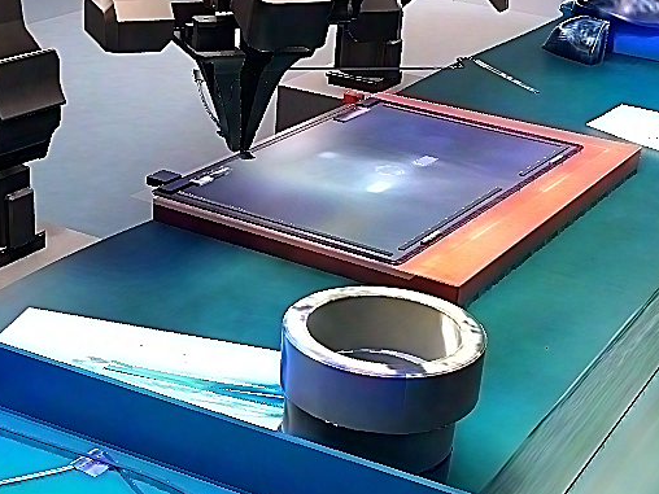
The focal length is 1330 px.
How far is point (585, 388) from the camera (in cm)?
86.2
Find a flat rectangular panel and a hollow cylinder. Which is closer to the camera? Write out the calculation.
Flat rectangular panel: at (365, 197), depth ≈ 109.3 cm
Hollow cylinder: at (314, 384), depth ≈ 69.4 cm
Compare the depths: 69.4 < 109.3
Closer to the camera: hollow cylinder
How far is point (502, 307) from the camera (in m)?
0.966
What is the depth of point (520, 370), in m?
0.880
